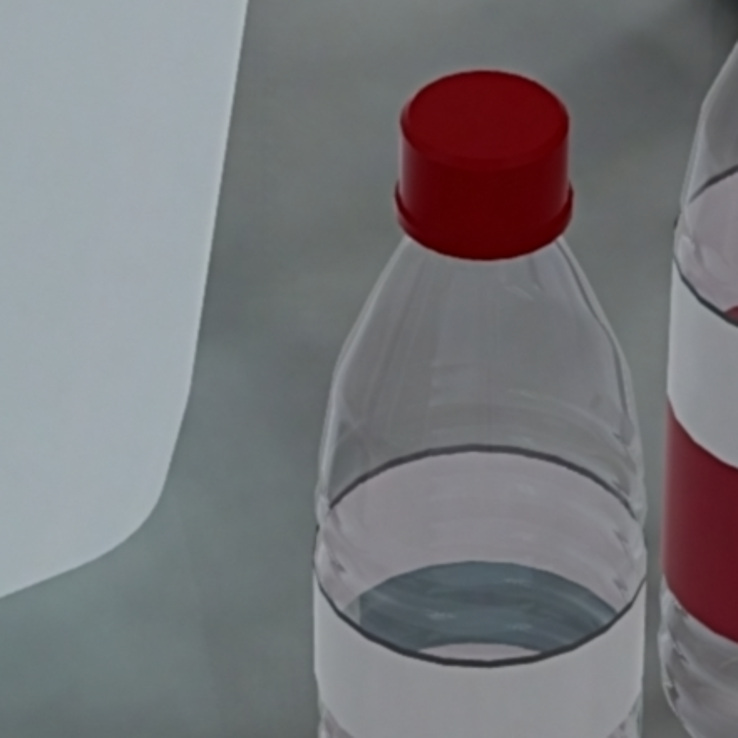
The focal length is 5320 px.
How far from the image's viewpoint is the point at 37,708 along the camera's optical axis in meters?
1.17

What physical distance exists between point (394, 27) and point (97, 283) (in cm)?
26.2

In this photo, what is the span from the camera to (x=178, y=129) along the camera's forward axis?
1110mm

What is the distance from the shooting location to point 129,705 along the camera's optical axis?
1.17 m

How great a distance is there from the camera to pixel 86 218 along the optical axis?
111.4 centimetres

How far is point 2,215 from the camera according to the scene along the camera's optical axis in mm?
1098

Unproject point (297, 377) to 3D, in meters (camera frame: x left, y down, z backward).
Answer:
(0.017, 0.002, -1.262)

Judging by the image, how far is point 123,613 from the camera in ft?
3.92

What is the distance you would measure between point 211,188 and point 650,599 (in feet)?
0.47

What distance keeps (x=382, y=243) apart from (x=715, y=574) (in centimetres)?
21.8

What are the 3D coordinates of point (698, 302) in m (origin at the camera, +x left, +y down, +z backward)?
(-0.067, -0.013, -1.074)

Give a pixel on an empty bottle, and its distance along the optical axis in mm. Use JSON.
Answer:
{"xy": [456, 348], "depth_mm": 974}

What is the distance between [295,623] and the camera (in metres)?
1.19

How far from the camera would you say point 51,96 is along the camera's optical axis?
1079 mm

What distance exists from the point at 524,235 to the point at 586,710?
0.11 metres
